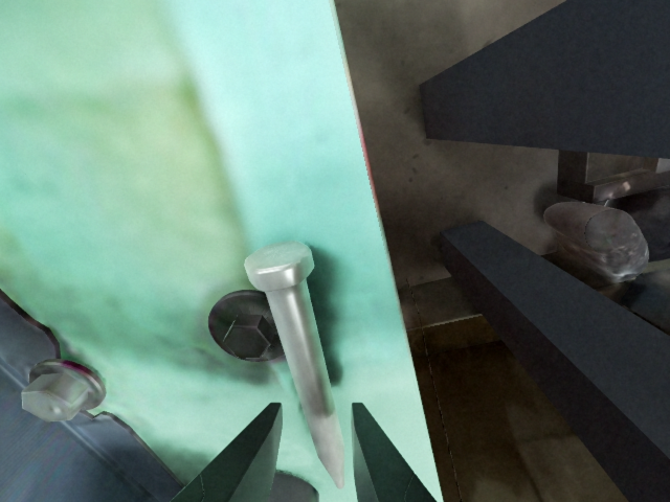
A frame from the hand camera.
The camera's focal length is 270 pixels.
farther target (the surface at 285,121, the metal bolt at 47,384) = metal bolt at 47,384
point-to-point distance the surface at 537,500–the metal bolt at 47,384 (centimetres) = 74.2
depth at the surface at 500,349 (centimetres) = 78.0
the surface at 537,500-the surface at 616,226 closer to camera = surface at 537,500
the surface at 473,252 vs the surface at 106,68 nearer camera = surface at 106,68
